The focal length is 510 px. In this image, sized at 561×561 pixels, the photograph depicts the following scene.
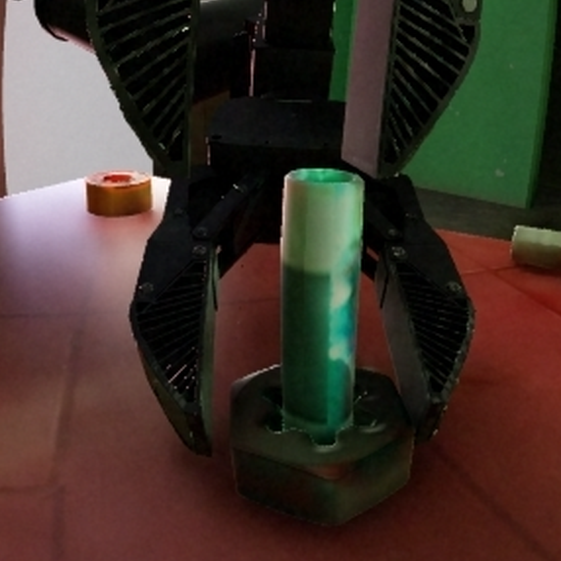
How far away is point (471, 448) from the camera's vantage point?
0.161m

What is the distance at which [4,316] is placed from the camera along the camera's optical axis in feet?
0.783

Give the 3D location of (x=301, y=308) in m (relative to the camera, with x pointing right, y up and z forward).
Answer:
(0.005, -0.007, 0.129)

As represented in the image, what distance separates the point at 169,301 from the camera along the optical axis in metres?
0.159

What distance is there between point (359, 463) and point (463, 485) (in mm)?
42

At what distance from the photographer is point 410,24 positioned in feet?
0.335

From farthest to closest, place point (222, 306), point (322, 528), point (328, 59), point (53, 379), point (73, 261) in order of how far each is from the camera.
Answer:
point (73, 261)
point (222, 306)
point (328, 59)
point (53, 379)
point (322, 528)

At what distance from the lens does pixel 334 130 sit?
0.215 metres

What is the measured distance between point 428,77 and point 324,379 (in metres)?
0.083

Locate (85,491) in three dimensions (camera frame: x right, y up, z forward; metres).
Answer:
(-0.063, -0.066, 0.144)

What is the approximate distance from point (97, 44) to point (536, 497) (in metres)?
0.169

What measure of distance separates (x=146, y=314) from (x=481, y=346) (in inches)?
5.96

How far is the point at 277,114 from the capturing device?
0.733ft

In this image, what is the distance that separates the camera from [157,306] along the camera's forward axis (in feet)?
0.522

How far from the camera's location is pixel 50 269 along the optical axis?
0.295 metres

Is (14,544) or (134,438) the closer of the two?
(14,544)

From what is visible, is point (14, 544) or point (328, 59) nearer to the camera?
point (14, 544)

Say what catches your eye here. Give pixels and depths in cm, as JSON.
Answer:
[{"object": "pipe nipple", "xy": [318, 383], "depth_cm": 13.7}, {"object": "hexagonal threading die", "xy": [285, 465], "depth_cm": 13.1}]
